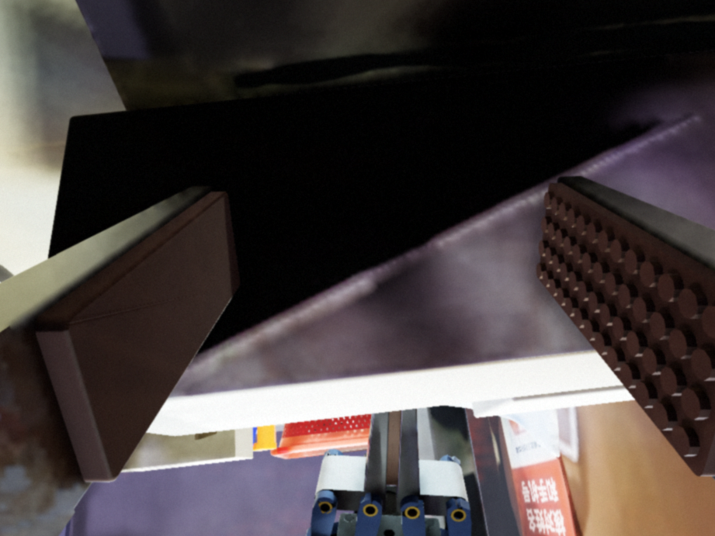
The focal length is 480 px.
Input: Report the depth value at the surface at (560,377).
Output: ~13.1 cm
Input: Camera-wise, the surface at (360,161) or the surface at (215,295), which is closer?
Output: The surface at (215,295)
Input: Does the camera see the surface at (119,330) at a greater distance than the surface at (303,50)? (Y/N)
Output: N
